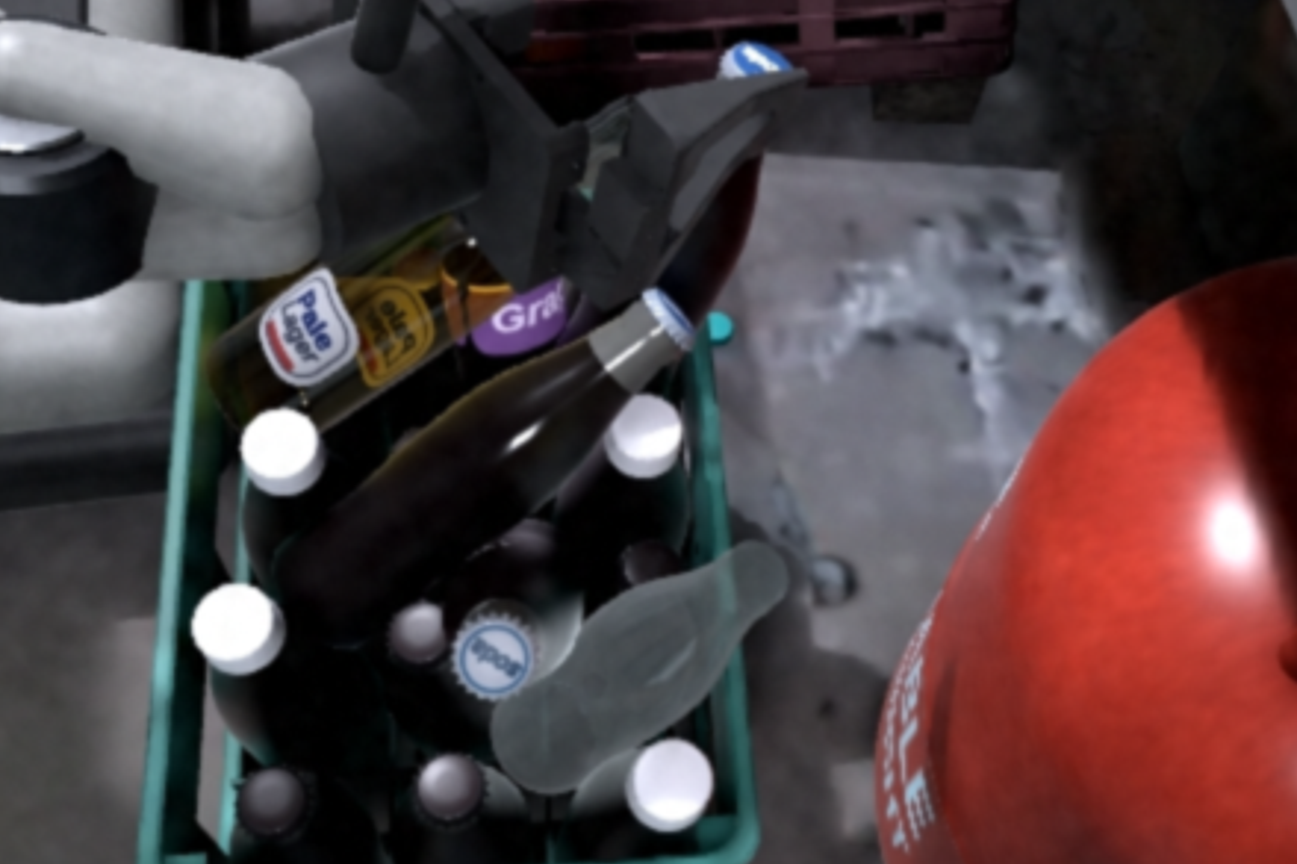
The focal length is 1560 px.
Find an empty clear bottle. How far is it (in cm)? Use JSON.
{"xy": [629, 694], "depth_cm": 60.0}
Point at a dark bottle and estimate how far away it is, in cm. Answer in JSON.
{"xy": [443, 508], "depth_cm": 61.5}
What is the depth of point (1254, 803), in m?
0.468
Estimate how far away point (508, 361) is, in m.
0.705
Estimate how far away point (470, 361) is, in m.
0.711
